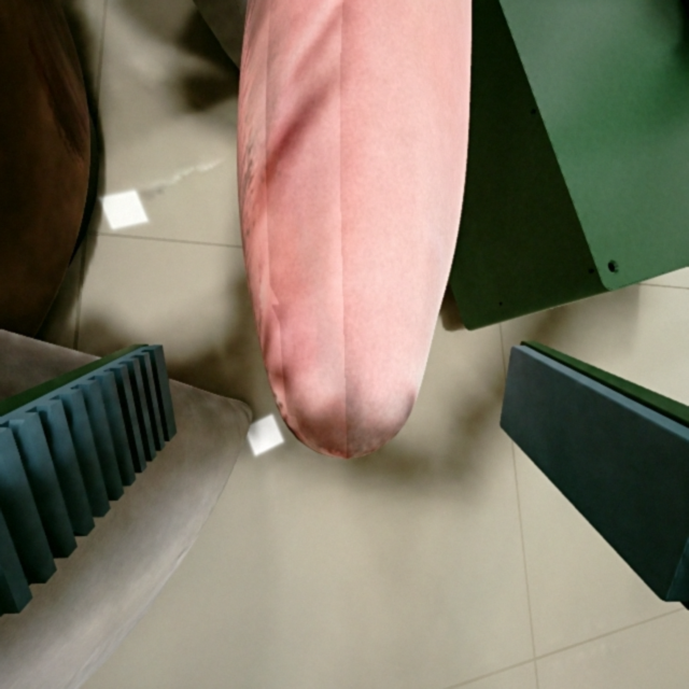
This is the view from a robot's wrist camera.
Find which of the surface at (374,582) and the surface at (572,219) lies farther from the camera.
the surface at (374,582)

Depth comparison between the pink pillow located at (323,204) and the surface at (554,511): which is farther?
the surface at (554,511)

Estimate depth: the surface at (222,245).
43.4 centimetres

How far into the scene is the surface at (674,352), counting from the camera?
66.6 centimetres

Range to the surface at (404,146)?
9.1 centimetres

Tell me the distance between the camera and the surface at (2,374).
12.1 centimetres

